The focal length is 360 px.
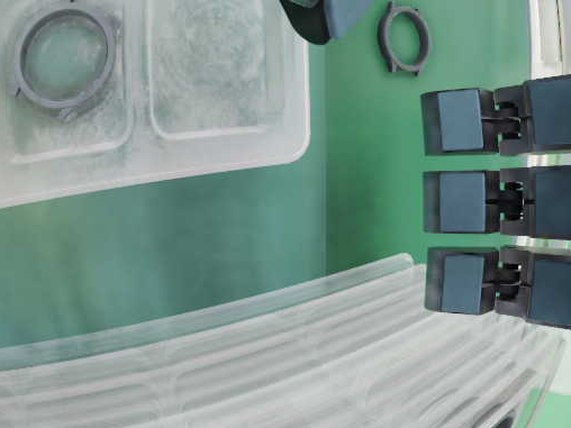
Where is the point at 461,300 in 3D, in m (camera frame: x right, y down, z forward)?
(0.065, 0.033, 0.122)

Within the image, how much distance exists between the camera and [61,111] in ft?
0.46

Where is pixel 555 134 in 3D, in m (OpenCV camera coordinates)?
(0.091, -0.027, 0.096)

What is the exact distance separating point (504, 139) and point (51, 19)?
206mm

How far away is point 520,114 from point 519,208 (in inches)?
1.44

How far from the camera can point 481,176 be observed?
0.390ft

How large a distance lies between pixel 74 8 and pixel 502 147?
0.19 meters

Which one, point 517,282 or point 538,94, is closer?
point 538,94

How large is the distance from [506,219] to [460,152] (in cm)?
3.4

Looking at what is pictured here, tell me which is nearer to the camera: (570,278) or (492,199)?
(570,278)

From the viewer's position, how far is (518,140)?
0.11 metres

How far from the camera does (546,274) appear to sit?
10.1cm

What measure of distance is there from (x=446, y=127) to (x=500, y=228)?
47 mm

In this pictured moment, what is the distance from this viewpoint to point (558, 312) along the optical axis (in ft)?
0.32

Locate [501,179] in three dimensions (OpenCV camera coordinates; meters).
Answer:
(0.085, -0.013, 0.124)

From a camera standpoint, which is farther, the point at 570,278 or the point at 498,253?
the point at 498,253

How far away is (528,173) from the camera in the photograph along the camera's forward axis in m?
0.11

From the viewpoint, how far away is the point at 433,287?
130 mm

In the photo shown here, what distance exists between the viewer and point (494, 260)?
0.399ft

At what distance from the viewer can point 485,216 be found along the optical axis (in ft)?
0.40
